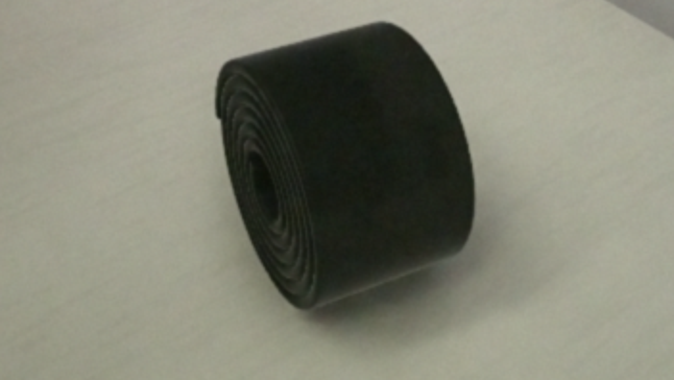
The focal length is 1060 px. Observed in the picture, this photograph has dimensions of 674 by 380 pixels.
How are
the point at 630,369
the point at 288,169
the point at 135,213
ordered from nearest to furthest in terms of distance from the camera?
the point at 288,169, the point at 630,369, the point at 135,213

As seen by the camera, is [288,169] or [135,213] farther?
[135,213]

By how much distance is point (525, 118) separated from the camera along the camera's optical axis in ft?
1.096

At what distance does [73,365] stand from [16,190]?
6.8 cm

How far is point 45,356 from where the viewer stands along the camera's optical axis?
0.263 meters

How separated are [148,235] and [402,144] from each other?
0.087 metres

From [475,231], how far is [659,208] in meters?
0.056

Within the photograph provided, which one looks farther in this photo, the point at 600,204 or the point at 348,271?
the point at 600,204

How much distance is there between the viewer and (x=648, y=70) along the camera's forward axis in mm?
354

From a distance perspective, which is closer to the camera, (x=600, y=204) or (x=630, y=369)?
(x=630, y=369)

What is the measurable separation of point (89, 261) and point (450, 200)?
101mm

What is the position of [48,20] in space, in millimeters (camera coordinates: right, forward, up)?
(-100, 370, 59)

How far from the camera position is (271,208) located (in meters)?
0.270

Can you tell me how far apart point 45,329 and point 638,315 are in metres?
0.151

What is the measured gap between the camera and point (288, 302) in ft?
0.896

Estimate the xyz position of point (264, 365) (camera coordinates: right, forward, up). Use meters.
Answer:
(-0.018, 0.261, -0.043)

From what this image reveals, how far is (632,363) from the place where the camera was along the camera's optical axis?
0.263 m

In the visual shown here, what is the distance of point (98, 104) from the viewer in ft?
1.101

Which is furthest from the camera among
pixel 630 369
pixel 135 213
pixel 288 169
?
pixel 135 213

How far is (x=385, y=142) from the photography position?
24.1 cm

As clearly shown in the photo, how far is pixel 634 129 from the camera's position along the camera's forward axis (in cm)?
33.1

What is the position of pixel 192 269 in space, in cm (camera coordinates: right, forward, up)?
(-3.8, 28.4, -2.1)

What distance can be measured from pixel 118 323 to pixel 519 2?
19.6 cm
